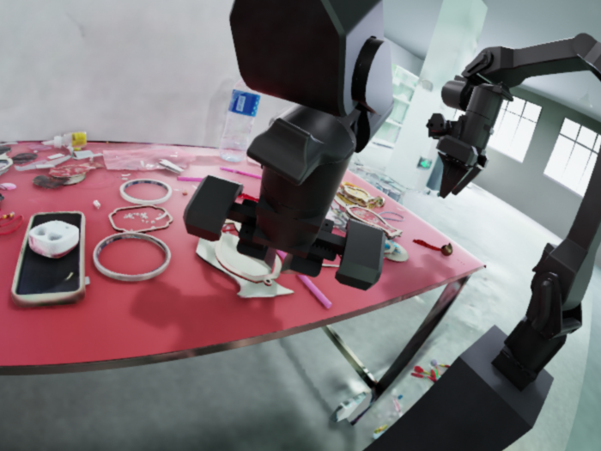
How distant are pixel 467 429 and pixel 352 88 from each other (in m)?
0.415

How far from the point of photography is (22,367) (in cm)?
15.0

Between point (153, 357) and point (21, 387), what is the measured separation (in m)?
0.937

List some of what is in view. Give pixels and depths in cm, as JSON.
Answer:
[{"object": "small glue bottle", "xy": [71, 140], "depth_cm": 50.2}, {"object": "white block", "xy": [54, 244], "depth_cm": 23.7}, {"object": "gold-rimmed ornament", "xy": [356, 191], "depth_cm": 71.8}, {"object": "clear water bottle", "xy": [235, 129], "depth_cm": 66.0}]

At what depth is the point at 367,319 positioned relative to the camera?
1.455m

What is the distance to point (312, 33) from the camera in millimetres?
106

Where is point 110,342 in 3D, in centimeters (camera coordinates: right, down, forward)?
(-16.0, 9.9, 20.9)

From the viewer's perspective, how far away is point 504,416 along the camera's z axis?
255 mm

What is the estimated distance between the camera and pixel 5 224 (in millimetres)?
260

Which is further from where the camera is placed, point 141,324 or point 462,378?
point 462,378

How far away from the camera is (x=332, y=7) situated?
0.307ft

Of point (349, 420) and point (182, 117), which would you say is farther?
point (349, 420)

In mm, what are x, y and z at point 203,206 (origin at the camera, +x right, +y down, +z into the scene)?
(-86, -17, 260)

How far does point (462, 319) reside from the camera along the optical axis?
5.444ft

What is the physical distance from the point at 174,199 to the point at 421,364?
1307 mm

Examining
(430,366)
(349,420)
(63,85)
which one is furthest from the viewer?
(430,366)

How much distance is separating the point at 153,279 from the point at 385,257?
0.354m

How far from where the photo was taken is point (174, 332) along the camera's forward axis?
245mm
